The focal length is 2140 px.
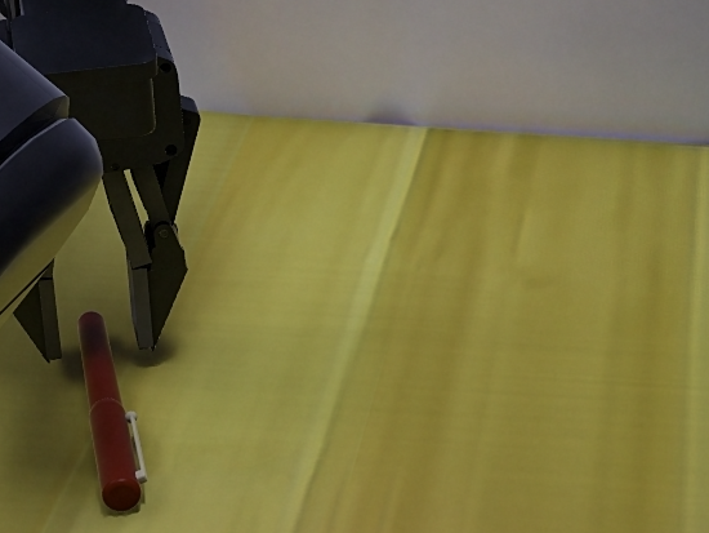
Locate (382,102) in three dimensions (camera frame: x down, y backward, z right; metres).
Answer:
(-0.084, -1.100, 0.014)

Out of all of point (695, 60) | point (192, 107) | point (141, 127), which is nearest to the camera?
point (141, 127)

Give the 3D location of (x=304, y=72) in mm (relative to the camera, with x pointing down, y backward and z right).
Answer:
(-99, -1101, -26)

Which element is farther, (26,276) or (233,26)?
(233,26)

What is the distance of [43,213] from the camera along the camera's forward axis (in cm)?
27.5

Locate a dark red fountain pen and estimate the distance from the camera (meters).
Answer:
(99, 386), 0.847 meters

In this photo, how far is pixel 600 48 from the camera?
3.480 ft

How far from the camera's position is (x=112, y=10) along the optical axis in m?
0.739

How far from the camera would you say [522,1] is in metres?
1.056

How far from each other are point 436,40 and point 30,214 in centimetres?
81.5

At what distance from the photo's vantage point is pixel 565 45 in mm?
1064

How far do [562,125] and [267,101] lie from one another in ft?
0.506

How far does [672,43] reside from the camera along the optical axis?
1.051 meters

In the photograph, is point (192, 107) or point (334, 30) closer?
point (192, 107)

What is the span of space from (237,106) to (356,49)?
0.243ft

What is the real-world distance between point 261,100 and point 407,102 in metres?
0.078

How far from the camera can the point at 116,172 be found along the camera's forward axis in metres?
0.843

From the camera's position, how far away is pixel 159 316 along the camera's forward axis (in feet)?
2.875
